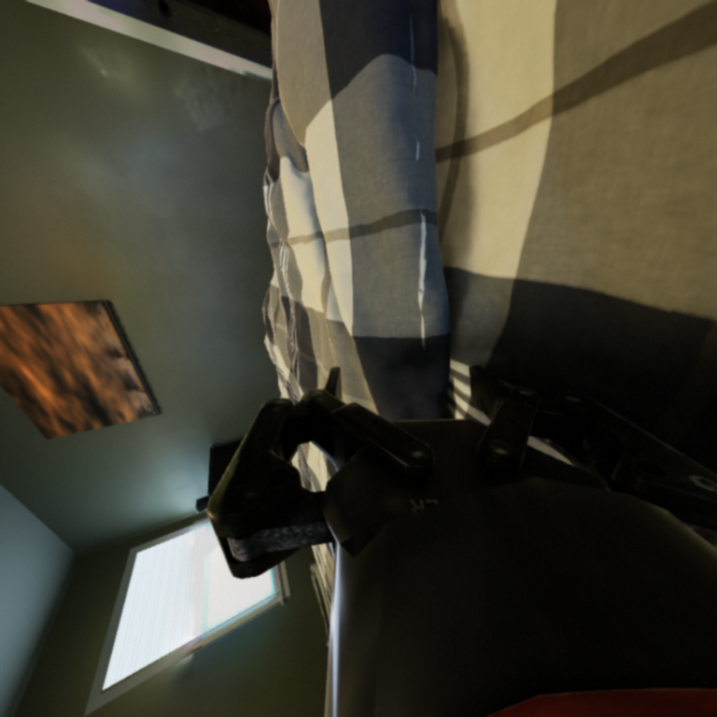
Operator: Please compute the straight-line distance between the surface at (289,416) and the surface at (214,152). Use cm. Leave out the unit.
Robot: 192.0
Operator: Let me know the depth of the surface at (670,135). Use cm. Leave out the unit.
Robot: 7.3
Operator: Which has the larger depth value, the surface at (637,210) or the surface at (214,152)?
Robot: surface at (214,152)
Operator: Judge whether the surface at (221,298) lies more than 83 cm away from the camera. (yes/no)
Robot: Yes
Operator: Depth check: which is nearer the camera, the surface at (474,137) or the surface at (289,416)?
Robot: surface at (289,416)
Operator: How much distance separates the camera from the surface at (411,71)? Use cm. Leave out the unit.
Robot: 13.0
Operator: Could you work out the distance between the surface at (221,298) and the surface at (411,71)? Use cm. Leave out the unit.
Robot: 188.0
